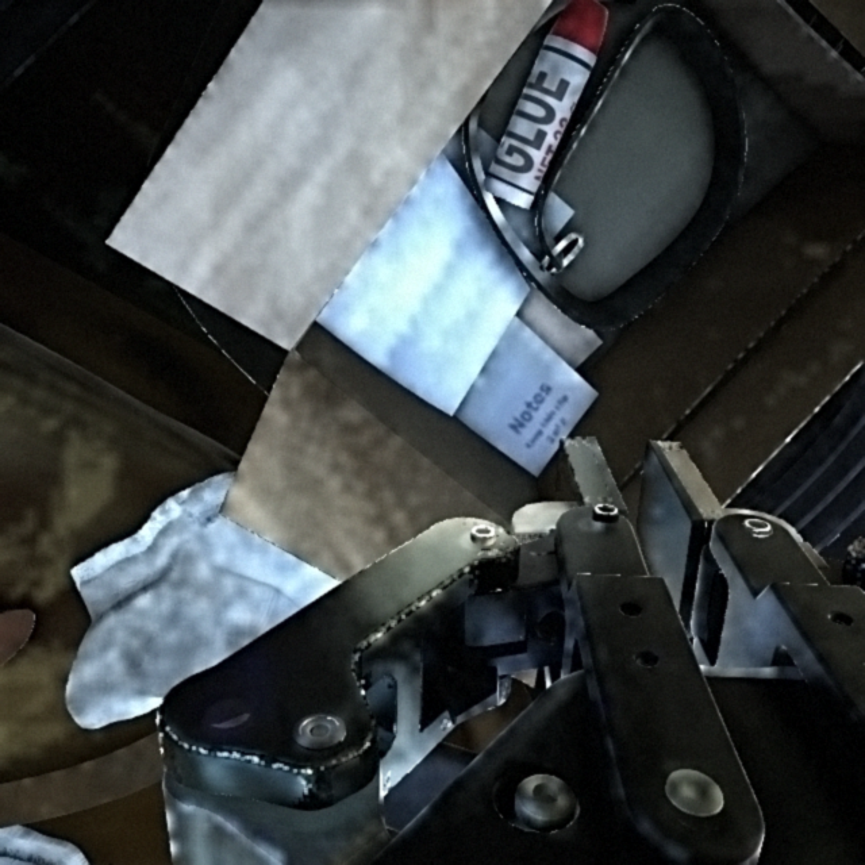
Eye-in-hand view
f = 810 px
required fingertip move to reach the point at (856, 220) = 194 mm right / 20 mm up / 328 mm forward
the point at (464, 246) lateral offset from jaws = 30 mm left
end effector lateral offset to the point at (433, 315) = 51 mm left
the paper leaflet at (541, 384) forward separation from the jaw tips along the gripper's axis = 399 mm
measured fingertip distance to the glue stick at (539, 95) = 406 mm
